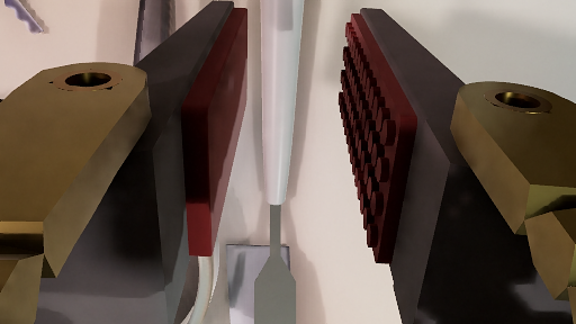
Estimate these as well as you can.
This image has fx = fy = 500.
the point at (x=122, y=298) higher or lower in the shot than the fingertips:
lower
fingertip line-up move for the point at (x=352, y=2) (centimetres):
2 to the right, then 0 up
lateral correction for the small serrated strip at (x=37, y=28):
left
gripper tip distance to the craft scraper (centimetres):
4
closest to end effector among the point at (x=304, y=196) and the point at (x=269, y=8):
point at (x=269, y=8)
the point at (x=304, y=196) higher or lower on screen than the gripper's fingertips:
lower
